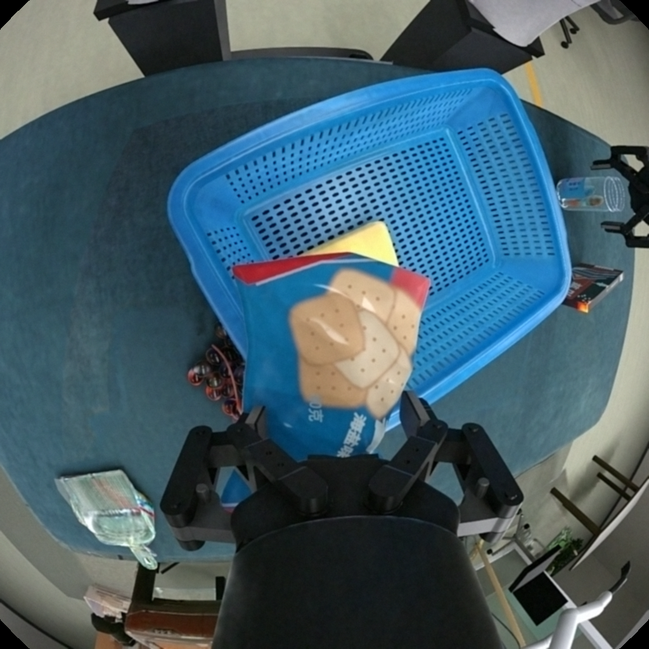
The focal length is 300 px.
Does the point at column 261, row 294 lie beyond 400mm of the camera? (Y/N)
N
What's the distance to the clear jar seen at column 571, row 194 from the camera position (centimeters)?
Looks like 31.8cm.
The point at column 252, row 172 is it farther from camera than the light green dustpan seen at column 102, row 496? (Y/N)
N
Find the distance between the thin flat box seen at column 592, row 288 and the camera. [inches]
The thin flat box seen at column 592, row 288 sits about 12.5in away.
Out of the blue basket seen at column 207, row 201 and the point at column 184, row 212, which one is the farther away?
The blue basket seen at column 207, row 201 is the more distant one.
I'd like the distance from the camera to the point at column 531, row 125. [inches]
8.4in.
